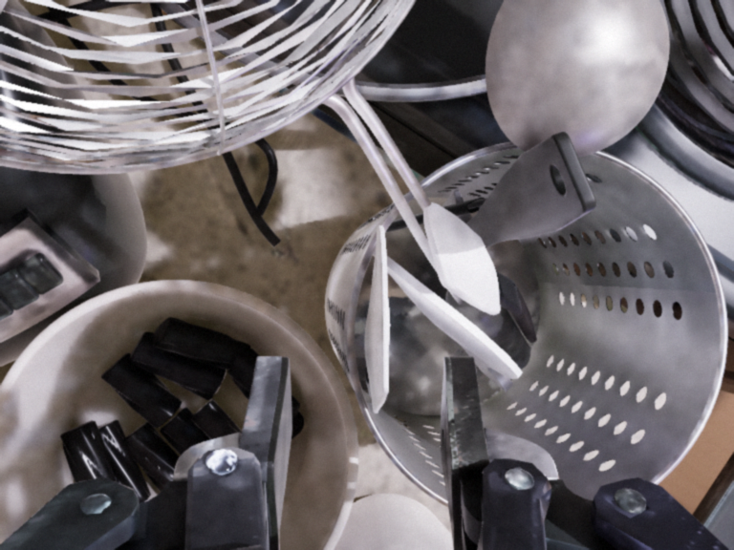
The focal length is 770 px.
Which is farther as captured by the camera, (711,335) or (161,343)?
(161,343)

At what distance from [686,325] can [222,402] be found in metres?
0.231

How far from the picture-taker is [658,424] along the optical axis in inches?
10.31

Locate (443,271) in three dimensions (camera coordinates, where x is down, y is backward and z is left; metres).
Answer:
(-0.001, -0.217, -0.022)

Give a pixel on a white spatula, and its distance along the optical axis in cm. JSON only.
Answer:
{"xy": [382, 337], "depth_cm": 17.3}

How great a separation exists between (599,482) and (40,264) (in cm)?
22.8

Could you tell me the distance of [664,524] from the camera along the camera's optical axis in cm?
11.7

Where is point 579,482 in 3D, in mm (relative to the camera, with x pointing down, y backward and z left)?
(72, -265, -74)

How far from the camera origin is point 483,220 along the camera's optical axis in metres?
0.284

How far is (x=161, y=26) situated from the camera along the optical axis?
0.392 meters

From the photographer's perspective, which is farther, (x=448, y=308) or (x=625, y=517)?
(x=448, y=308)

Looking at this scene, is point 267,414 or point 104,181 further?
point 104,181

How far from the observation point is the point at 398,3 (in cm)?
15.8

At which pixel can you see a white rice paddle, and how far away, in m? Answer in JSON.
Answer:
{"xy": [476, 344], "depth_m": 0.248}

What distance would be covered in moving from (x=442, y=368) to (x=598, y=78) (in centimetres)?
23.8

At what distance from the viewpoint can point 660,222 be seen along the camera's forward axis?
256mm

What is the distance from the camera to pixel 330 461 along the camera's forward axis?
357 mm

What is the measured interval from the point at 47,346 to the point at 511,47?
229mm

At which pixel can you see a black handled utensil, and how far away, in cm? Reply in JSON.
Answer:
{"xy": [549, 191], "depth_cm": 18.1}

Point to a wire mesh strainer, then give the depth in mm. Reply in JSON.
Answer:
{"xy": [297, 103], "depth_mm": 162}

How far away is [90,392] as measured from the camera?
37.5 centimetres
